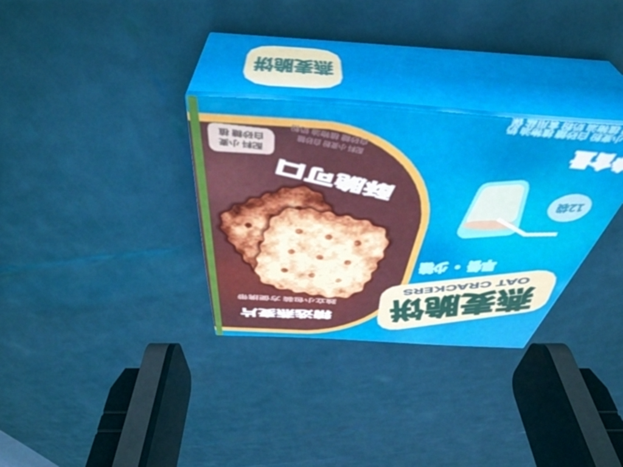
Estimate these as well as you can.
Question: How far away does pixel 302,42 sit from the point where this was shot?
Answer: 18 cm.

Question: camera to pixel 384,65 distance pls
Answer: 17 cm.

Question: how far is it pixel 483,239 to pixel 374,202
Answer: 5 cm.

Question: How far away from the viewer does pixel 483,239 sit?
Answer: 19 cm.

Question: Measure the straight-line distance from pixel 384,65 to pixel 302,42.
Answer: 3 cm.

